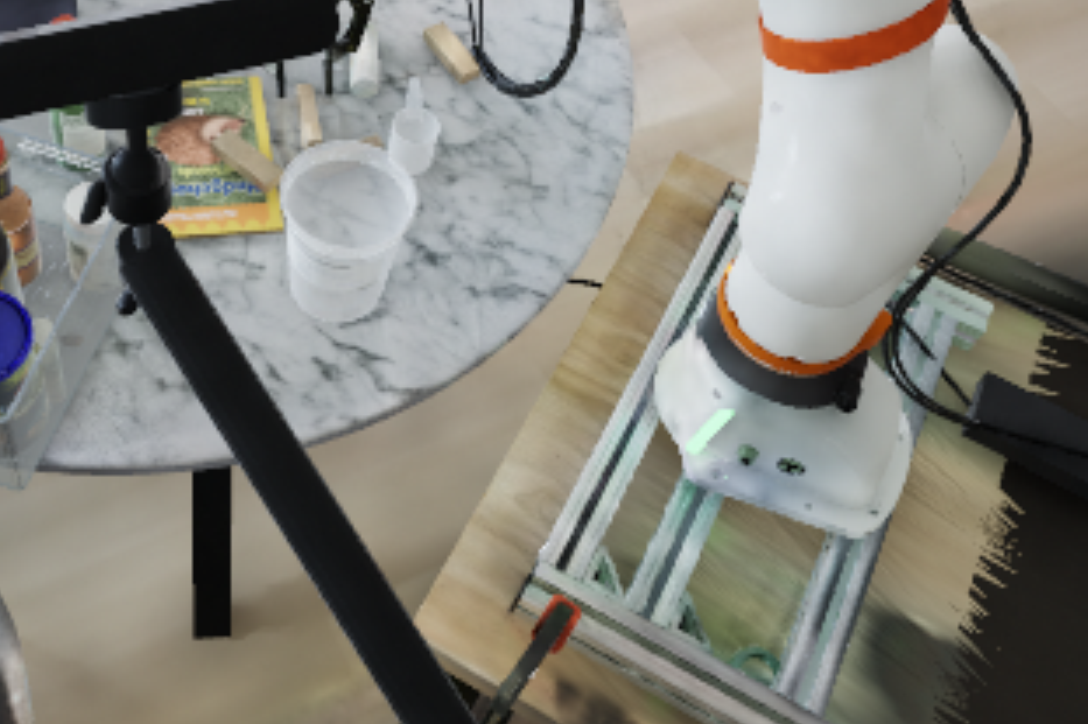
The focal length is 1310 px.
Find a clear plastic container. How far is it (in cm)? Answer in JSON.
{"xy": [348, 264], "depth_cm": 108.7}
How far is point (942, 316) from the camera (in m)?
1.244
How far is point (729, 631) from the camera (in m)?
1.076
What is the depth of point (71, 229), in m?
1.103
